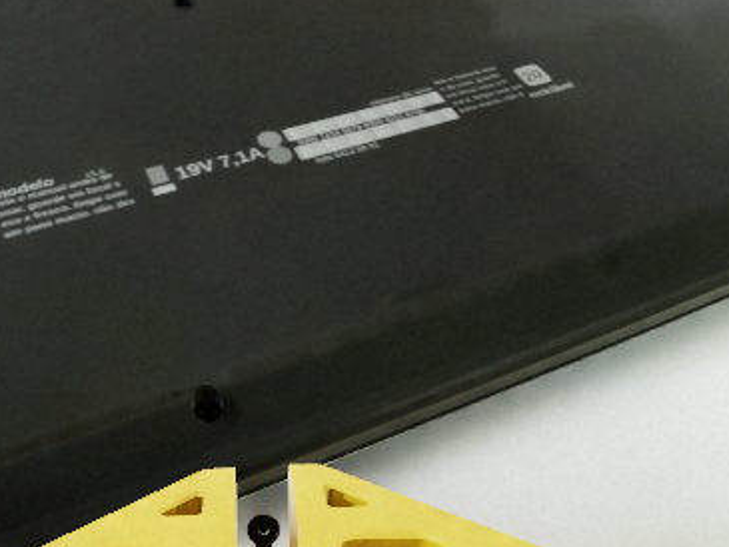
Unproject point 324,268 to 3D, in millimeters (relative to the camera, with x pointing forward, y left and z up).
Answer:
(149, 9, 1)

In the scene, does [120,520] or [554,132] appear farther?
[554,132]

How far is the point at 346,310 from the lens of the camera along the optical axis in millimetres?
144

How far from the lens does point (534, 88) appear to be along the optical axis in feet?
0.655

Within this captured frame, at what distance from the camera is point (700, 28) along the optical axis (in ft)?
0.759

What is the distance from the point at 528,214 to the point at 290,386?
0.073 metres

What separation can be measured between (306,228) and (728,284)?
0.347ft

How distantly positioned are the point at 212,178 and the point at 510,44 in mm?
104

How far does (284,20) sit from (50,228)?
0.102 metres

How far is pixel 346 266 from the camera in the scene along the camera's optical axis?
151 millimetres

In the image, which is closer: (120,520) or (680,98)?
(120,520)

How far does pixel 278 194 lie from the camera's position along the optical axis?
160mm

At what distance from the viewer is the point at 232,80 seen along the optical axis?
0.602 ft

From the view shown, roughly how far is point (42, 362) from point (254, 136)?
0.253 feet

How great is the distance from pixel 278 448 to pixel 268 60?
111mm

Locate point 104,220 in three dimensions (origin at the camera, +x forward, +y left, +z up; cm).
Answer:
(14.6, 5.8, 1.2)

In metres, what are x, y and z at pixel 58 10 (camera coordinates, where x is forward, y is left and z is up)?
(0.195, 0.091, 0.079)

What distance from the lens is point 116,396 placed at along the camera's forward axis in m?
0.122

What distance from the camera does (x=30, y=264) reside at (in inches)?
5.35

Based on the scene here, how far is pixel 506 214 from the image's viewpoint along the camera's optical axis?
169 mm
